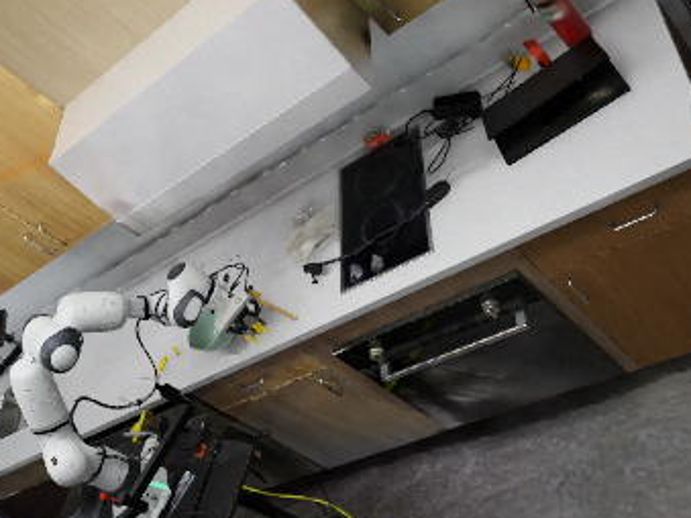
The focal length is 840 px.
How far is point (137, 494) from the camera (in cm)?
182.9
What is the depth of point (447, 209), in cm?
222.9
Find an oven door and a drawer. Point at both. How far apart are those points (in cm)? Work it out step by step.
Oven door: at (510, 345), depth ~ 236.7 cm
Drawer: at (659, 204), depth ~ 192.0 cm
Offset across the image ~ 41.8 cm
Depth offset = 236.7 - 192.0 = 44.7 cm
Total distance = sqrt(offset across the image**2 + depth offset**2) = sqrt(41.8**2 + 44.7**2) = 61.2 cm
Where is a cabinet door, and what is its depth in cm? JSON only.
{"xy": [9, 145], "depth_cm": 229.1}
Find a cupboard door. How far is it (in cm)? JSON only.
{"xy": [325, 429], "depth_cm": 288.2}
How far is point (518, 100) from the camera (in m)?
2.15
